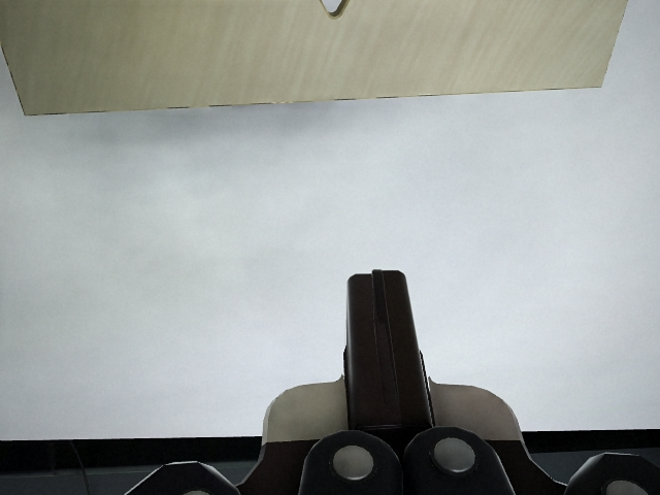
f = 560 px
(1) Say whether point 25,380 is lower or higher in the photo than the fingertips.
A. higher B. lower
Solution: B.
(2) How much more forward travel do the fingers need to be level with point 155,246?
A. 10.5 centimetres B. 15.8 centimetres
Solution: B.
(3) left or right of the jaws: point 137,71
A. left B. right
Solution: A.
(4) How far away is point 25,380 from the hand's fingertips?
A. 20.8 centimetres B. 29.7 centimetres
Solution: B.
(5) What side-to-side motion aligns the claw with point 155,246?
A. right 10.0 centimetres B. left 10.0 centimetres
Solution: B.
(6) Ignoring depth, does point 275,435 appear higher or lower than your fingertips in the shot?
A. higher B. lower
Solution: B.
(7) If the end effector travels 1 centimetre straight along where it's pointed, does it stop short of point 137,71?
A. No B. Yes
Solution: B.
